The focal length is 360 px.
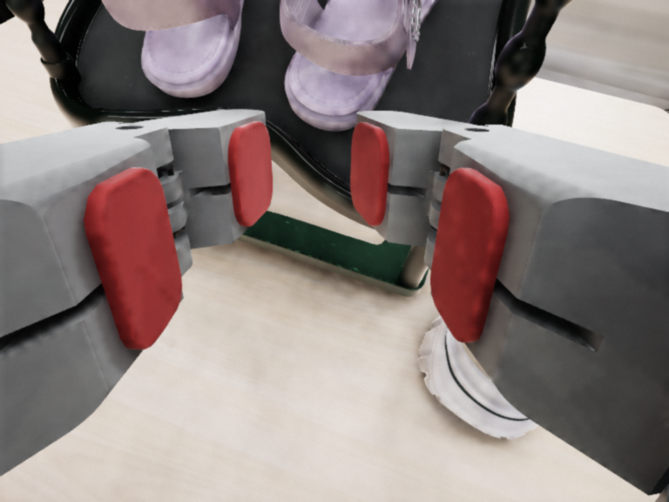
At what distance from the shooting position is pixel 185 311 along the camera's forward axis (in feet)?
0.845

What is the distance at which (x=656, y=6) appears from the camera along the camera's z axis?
54.21 inches

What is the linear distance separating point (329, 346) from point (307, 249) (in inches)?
3.16

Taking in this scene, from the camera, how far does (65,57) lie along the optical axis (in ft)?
0.709

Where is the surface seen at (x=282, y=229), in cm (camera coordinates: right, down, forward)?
(-4.3, -1.8, 30.0)

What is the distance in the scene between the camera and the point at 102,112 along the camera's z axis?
0.202m

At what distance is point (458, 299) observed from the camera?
0.067m

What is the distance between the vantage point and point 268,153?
127mm

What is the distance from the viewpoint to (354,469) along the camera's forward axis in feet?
0.696

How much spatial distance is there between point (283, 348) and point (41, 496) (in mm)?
150

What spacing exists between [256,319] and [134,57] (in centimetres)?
18.6

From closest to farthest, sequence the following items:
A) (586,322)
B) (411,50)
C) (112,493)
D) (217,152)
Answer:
1. (586,322)
2. (217,152)
3. (411,50)
4. (112,493)

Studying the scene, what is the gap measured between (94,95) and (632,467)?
285 millimetres

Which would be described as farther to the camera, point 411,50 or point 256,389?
point 256,389

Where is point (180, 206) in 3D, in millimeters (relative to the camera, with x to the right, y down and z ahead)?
(-40, -12, 94)

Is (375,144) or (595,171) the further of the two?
(375,144)

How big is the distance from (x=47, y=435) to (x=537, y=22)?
166mm

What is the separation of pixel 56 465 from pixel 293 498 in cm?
13.5

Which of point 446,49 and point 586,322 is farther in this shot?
point 446,49

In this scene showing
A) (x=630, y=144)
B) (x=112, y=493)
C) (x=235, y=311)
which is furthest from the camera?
(x=630, y=144)

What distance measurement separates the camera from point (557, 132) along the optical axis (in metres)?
0.400

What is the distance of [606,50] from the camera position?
1538 mm

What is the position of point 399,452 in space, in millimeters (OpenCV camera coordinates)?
(39, 122, 218)
